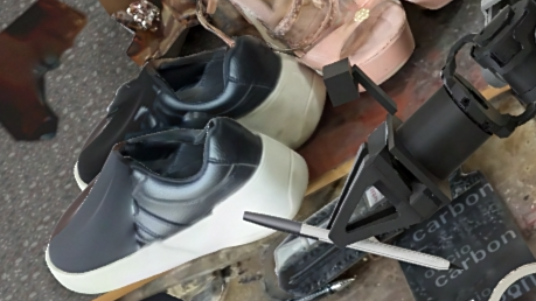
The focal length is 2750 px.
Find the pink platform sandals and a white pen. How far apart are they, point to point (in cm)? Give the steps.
Pink platform sandals: at (349, 19), depth ≈ 261.8 cm
White pen: at (395, 252), depth ≈ 224.6 cm
Offset in the image plane ≈ 23.3 cm
Depth offset = 261.8 − 224.6 = 37.2 cm
Total distance = √(offset in the image plane² + depth offset²) = √(23.3² + 37.2²) = 43.9 cm
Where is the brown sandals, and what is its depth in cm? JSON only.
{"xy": [162, 25], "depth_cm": 273.0}
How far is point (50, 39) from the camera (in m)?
2.918
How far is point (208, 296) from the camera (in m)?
2.612
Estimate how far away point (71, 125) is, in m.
2.819
